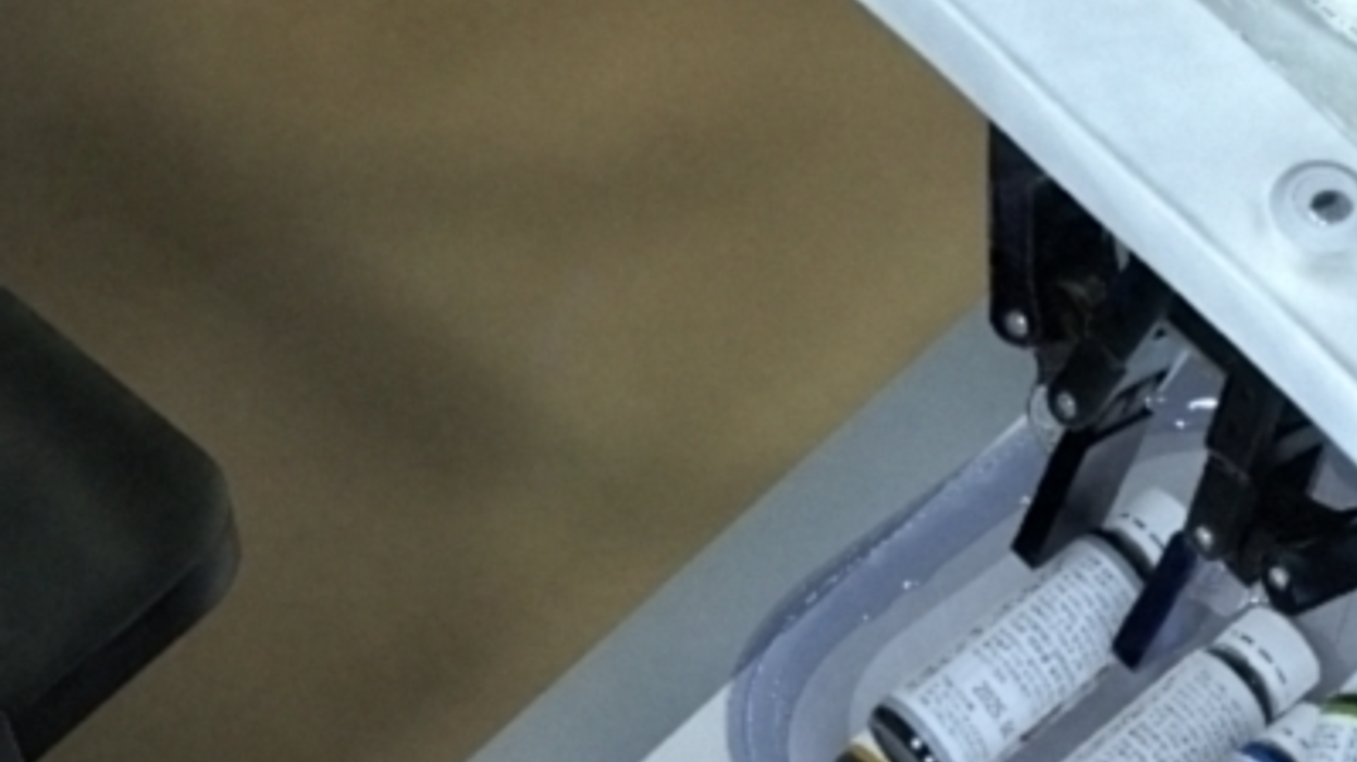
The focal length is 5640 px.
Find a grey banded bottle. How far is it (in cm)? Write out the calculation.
Position in the image: (1001, 651)
Endpoints: (981, 615), (1057, 707)
Size in the image = √((1057 - 981)² + (707 - 615)²) = 119 px
Physical size ≈ 2.4 cm
Distance = focal length · physical size / size in the image = 5640 · 2.4 / 119 = 113.7 cm
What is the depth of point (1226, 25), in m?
0.995
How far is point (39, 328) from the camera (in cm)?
127.3
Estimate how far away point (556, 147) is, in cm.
220.6
